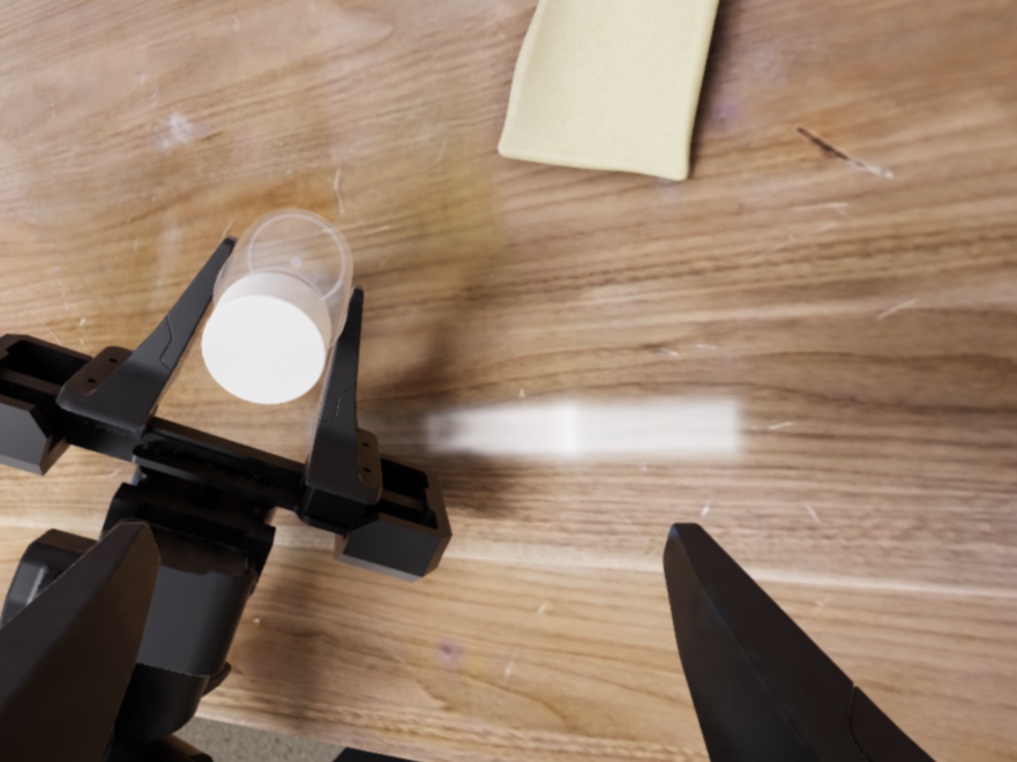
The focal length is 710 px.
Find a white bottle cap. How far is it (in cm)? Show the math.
Location: (271, 320)
Edges: (246, 400), (288, 276)
Size in pixels = sqrt((288 - 246)^2 + (400 - 276)^2) = 131 px
Physical size: about 4.1 cm
Depth = focal length * physical size / size in pixels = 710 * 4.1 / 131 = 22.2 cm
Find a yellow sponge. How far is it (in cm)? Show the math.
Location: (648, 7)
Edges: (529, 24), (707, 57)
Size in pixels = sqrt((707 - 529)^2 + (57 - 24)^2) = 181 px
Physical size: about 7.3 cm
Depth = focal length * physical size / size in pixels = 710 * 7.3 / 181 = 28.6 cm
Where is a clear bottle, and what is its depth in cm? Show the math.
Location: (279, 236)
Edges: (233, 250), (350, 289)
Size in pixels = sqrt((350 - 233)^2 + (289 - 250)^2) = 123 px
Physical size: about 4.1 cm
Depth = focal length * physical size / size in pixels = 710 * 4.1 / 123 = 23.7 cm
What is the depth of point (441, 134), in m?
0.33
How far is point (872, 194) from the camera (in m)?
0.27
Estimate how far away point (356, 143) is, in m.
0.35
